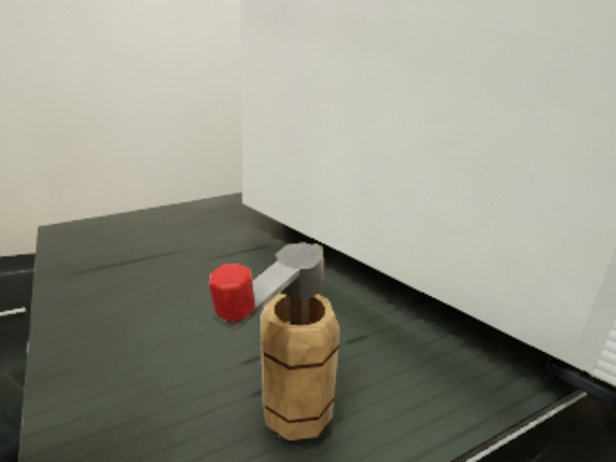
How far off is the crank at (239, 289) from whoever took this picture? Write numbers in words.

one hundred sixty-six millimetres

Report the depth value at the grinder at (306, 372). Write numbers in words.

two hundred twenty-eight millimetres

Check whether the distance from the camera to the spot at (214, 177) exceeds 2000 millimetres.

no

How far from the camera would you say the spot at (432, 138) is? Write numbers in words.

three hundred eleven millimetres

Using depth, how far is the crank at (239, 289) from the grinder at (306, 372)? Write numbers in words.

eighty-seven millimetres

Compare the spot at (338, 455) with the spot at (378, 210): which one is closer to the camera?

the spot at (338, 455)

